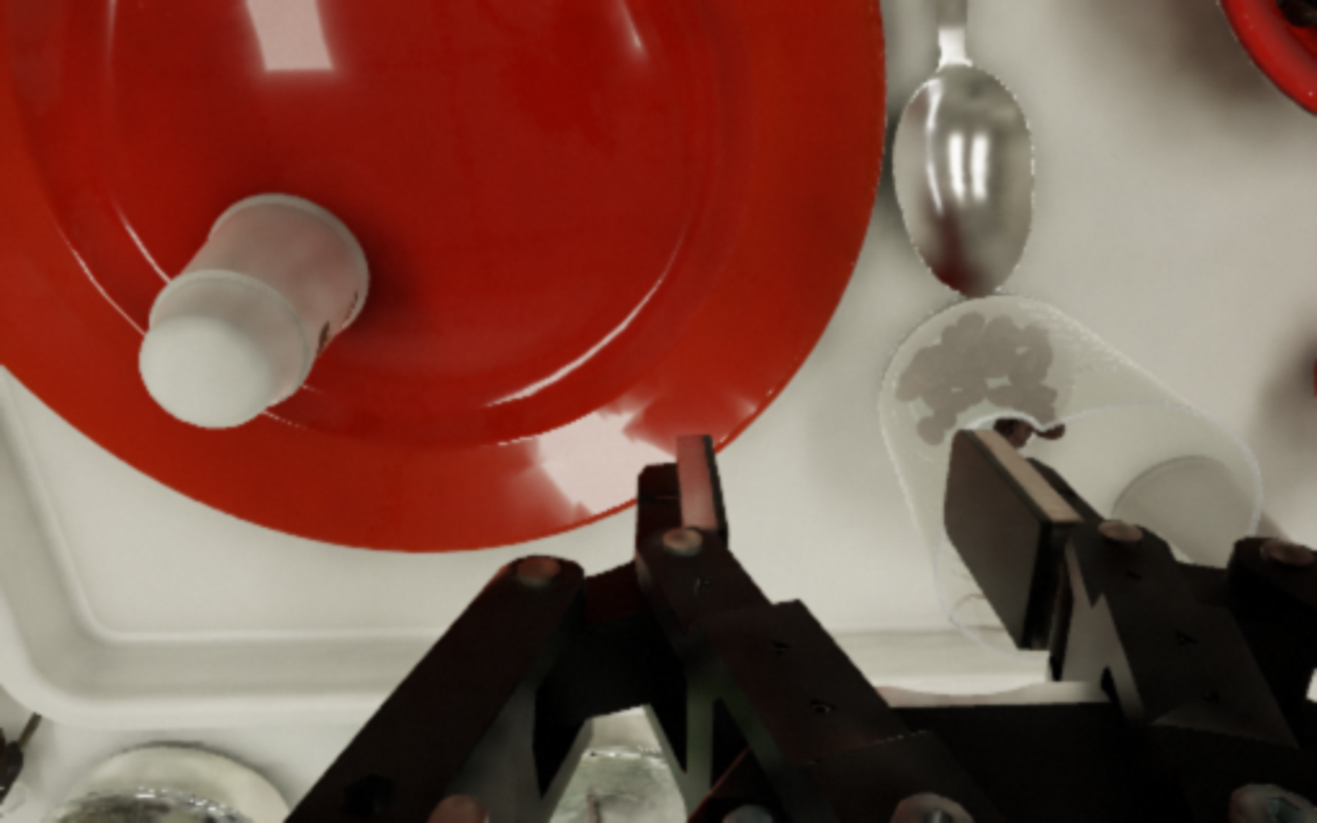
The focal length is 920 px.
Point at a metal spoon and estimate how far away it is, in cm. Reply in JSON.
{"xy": [986, 222], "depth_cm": 26.6}
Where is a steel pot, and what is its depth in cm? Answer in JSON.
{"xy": [232, 783], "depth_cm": 37.2}
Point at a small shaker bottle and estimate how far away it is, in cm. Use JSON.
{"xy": [271, 263], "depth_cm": 22.8}
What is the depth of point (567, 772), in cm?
11.6
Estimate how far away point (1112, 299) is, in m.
0.294
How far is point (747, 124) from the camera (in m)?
0.249
